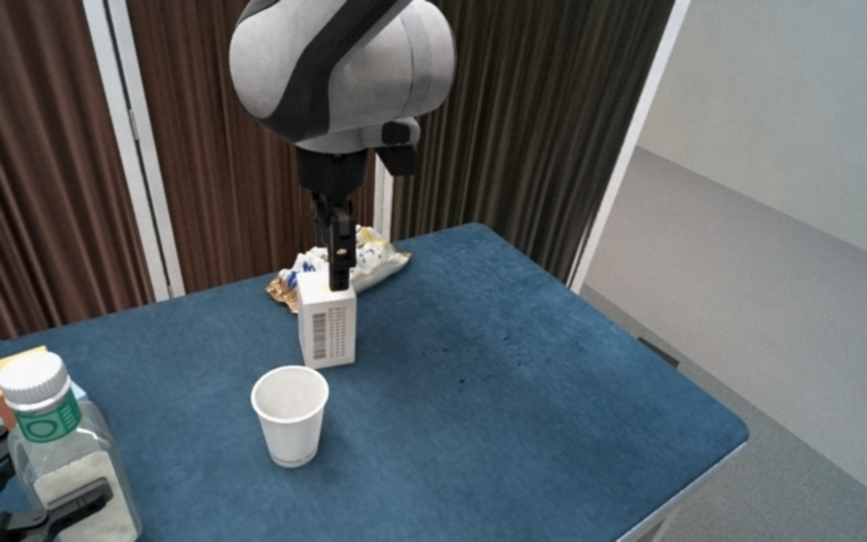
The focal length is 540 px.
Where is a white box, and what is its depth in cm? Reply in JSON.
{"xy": [328, 316], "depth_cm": 64.7}
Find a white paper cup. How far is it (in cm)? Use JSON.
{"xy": [282, 410], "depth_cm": 59.2}
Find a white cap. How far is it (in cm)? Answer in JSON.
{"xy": [49, 368], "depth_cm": 36.0}
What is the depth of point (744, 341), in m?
2.066
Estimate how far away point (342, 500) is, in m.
0.547
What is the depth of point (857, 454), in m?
1.660
